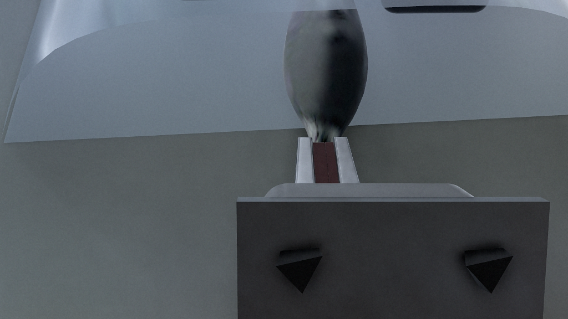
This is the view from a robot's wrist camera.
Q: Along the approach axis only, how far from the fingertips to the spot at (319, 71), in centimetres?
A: approximately 2.5 cm
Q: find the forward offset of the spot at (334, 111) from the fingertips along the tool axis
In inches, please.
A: approximately 0.7 in
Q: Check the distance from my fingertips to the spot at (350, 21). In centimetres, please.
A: approximately 5.3 cm
